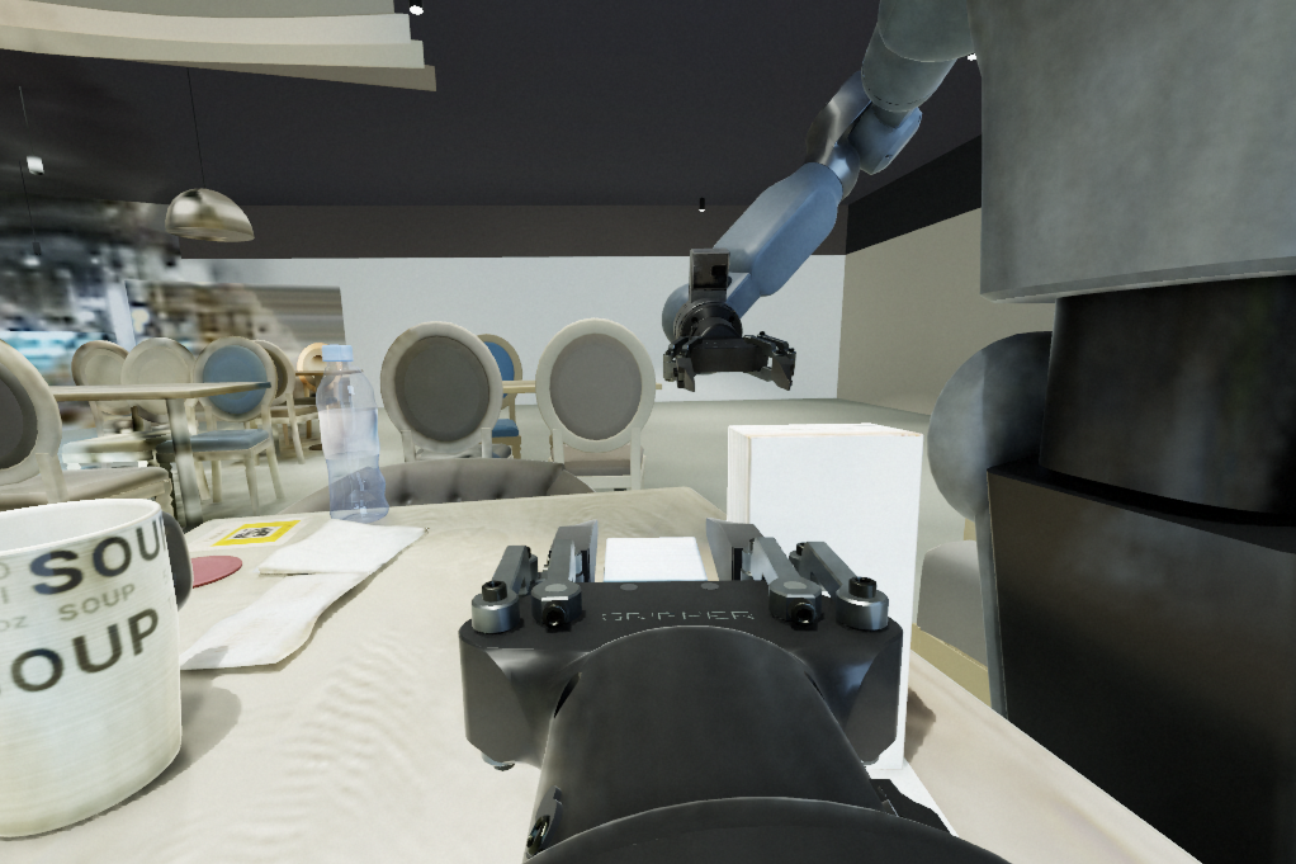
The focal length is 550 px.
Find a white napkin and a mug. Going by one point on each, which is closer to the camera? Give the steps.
White napkin: pixel (302, 557), depth ≈ 54.2 cm
Mug: pixel (47, 675), depth ≈ 22.8 cm
Compare the depths: 22.8 < 54.2
Answer: mug
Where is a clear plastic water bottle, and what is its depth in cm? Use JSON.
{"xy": [346, 434], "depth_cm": 64.7}
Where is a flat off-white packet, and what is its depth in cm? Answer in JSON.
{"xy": [265, 633], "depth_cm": 39.5}
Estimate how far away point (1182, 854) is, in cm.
22.1
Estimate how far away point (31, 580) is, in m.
0.221
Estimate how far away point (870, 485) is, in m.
0.244
